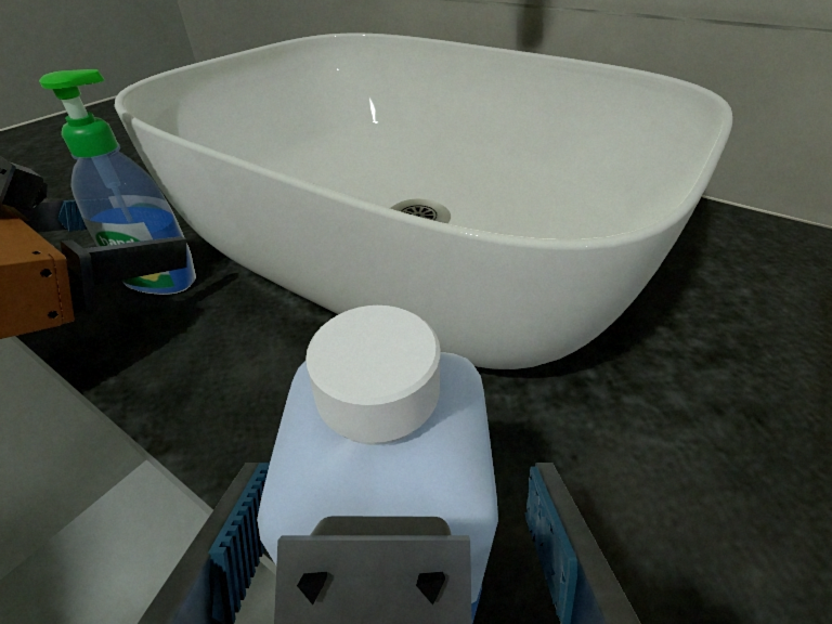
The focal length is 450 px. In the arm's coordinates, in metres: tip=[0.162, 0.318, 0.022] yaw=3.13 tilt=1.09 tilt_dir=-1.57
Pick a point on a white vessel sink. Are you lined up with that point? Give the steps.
White vessel sink: at (475, 209)
Spot straight below the gripper: (405, 581)
Error right in the picture ≈ 0.062 m
Error up in the picture ≈ 0.326 m
Picture right, in the arm's axes = (cos(yaw), sin(yaw)) = (cos(3.13), sin(3.13)) = (-1.000, 0.012)
Picture up, in the arm's axes = (-sin(yaw), cos(yaw)) = (-0.012, -1.000)
Move = error right * picture right + error up * picture up = 0.062 * (-1.000, 0.012) + 0.326 * (-0.012, -1.000) = (-0.066, -0.325) m
New position = tip + move = (0.162, 0.318) + (-0.066, -0.325) = (0.096, -0.007) m
Length of the move = sqrt((-0.066)^2 + (-0.325)^2) = 0.332 m
Lined up (within 0.02 m)? 0.332 >= 0.02, so no
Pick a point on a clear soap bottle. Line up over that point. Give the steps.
Clear soap bottle: at (103, 183)
Spot straight below the gripper: (405, 581)
Error right in the picture ≈ -0.212 m
Error up in the picture ≈ 0.217 m
Picture right, in the arm's axes = (cos(yaw), sin(yaw)) = (cos(3.13), sin(3.13)) = (-1.000, 0.012)
Picture up, in the arm's axes = (-sin(yaw), cos(yaw)) = (-0.012, -1.000)
Move = error right * picture right + error up * picture up = -0.212 * (-1.000, 0.012) + 0.217 * (-0.012, -1.000) = (0.209, -0.220) m
New position = tip + move = (0.162, 0.318) + (0.209, -0.220) = (0.371, 0.098) m
Length of the move = sqrt(0.209^2 + (-0.220)^2) = 0.303 m
Already lined up (within 0.02 m)? 0.303 >= 0.02, so no
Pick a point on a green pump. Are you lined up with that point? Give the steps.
Green pump: at (83, 129)
Spot straight below the gripper: (405, 581)
Error right in the picture ≈ -0.212 m
Error up in the picture ≈ 0.224 m
Picture right, in the arm's axes = (cos(yaw), sin(yaw)) = (cos(3.13), sin(3.13)) = (-1.000, 0.012)
Picture up, in the arm's axes = (-sin(yaw), cos(yaw)) = (-0.012, -1.000)
Move = error right * picture right + error up * picture up = -0.212 * (-1.000, 0.012) + 0.224 * (-0.012, -1.000) = (0.209, -0.227) m
New position = tip + move = (0.162, 0.318) + (0.209, -0.227) = (0.371, 0.091) m
Length of the move = sqrt(0.209^2 + (-0.227)^2) = 0.309 m
Lined up (within 0.02 m)? 0.309 >= 0.02, so no
